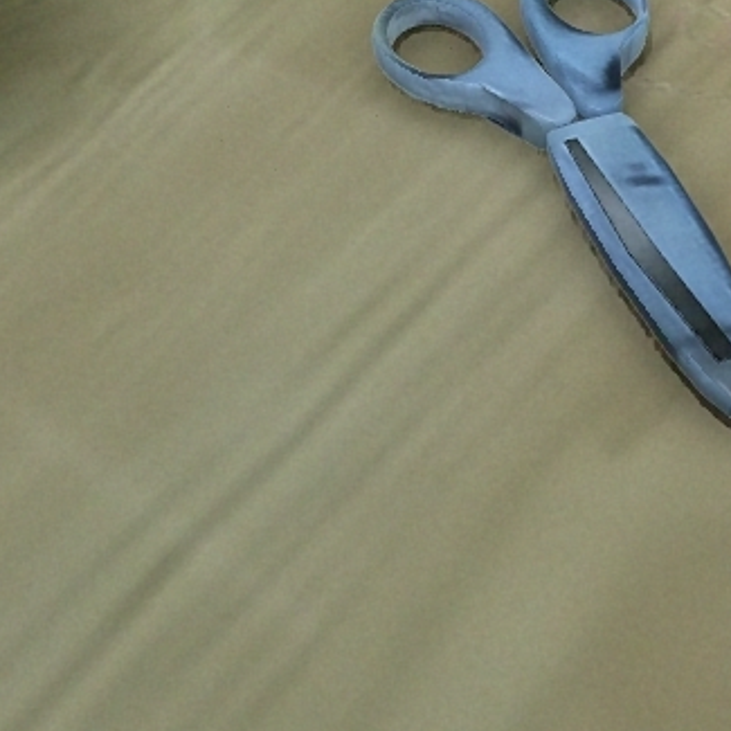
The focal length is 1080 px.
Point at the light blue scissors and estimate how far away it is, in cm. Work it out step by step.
Position in the image: (511, 66)
Endpoints: (405, 89), (647, 29)
Size in the image = sqrt((647 - 405)**2 + (89 - 29)**2) = 249 px
Real size ~ 5.5 cm
Distance = focal length * real size / size in the image = 1080 * 5.5 / 249 = 23.9 cm
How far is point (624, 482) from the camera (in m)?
0.172
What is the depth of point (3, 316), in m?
0.203
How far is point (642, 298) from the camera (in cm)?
18.8
